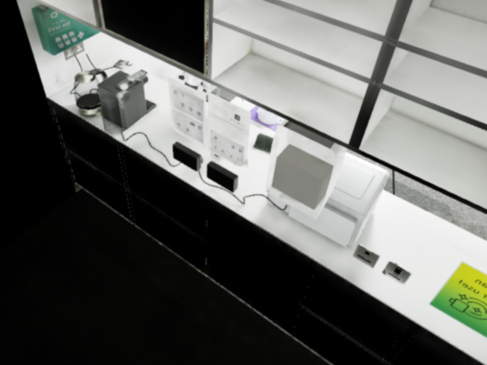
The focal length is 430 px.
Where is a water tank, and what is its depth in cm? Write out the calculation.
Location: (108, 121)
Edge pixels: (107, 93), (114, 136)
Apparent span = √((114 − 107)² + (136 − 93)²) = 44 px
True span ≈ 24.0 cm
Distance = focal length × true span ÷ apparent span = 430 × 24.0 ÷ 44 = 234.5 cm
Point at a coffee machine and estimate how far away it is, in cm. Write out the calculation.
Location: (133, 92)
Edge pixels: (115, 72), (145, 115)
Apparent span = √((145 − 115)² + (115 − 72)²) = 52 px
True span ≈ 29.2 cm
Distance = focal length × true span ÷ apparent span = 430 × 29.2 ÷ 52 = 241.5 cm
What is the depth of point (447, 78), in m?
1.216
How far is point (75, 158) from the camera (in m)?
2.835
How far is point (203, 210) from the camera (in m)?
2.187
